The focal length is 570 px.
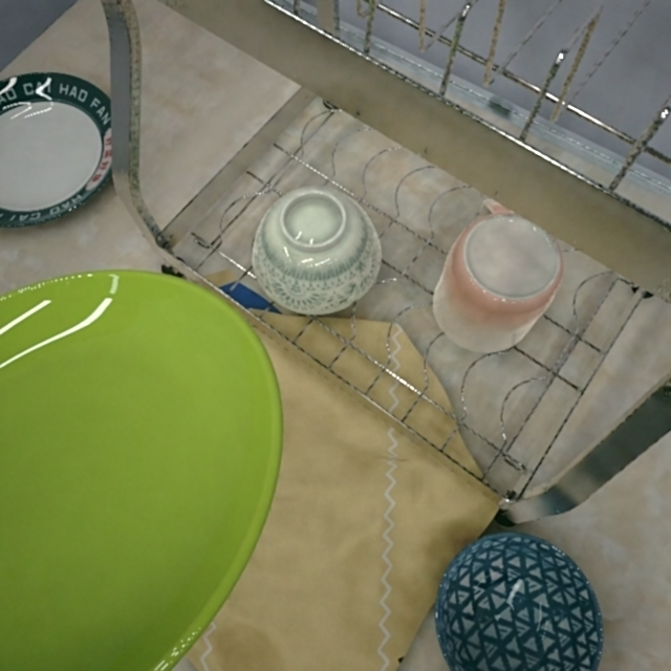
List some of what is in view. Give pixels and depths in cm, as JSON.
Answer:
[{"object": "silver dish rack", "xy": [375, 83], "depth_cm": 18.8}, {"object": "grey green patterned bowl", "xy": [312, 233], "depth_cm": 45.8}, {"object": "pink mug", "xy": [510, 275], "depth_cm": 40.9}]

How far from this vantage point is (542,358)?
534 millimetres

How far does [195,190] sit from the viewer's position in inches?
23.71

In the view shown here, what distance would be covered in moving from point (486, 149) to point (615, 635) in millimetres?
441

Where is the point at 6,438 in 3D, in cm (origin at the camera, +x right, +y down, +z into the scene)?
(-10.8, 3.4, 18.7)

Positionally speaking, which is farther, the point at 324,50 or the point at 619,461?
the point at 619,461

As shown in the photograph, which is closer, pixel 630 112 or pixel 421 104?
pixel 421 104

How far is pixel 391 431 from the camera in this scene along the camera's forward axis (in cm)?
49.5

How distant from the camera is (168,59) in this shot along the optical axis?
2.183 feet

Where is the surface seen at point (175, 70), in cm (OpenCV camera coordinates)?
(-18.5, -30.6, 65.9)

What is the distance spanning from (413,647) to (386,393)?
203 millimetres

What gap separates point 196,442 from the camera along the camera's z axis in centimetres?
17.5

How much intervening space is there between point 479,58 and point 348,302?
28.3 cm

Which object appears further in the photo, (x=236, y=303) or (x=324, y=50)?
(x=236, y=303)

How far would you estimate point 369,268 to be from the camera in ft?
1.59

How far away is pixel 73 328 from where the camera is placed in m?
0.21

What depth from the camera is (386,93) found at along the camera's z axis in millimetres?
188

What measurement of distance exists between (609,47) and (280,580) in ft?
1.35
